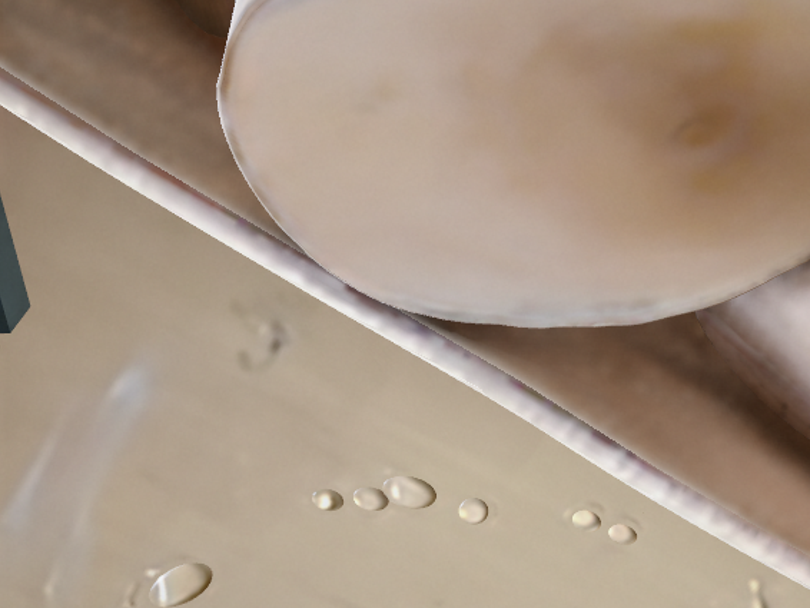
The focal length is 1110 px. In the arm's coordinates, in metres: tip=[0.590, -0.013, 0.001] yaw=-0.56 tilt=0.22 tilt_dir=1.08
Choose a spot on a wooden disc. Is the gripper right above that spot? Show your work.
Wooden disc: pixel (528, 53)
Spot straight below the gripper: (555, 100)
Error right in the image ≈ -0.003 m
Error up in the image ≈ 0.004 m
Image right, in the arm's axes = (cos(yaw), sin(yaw)) = (cos(-0.56), sin(-0.56)) = (0.847, -0.531)
Image up, in the arm's axes = (-sin(yaw), cos(yaw)) = (0.531, 0.847)
Move = error right × image right + error up × image up = -0.003 × (0.847, -0.531) + 0.004 × (0.531, 0.847) = (0.000, 0.005) m
Goal = tip + move = (0.590, -0.013) + (0.000, 0.005) = (0.590, -0.008) m
Distance to move = √(0.000² + 0.005²) = 0.005 m
Lined up (within 0.02 m)? 0.005 < 0.02, so yes
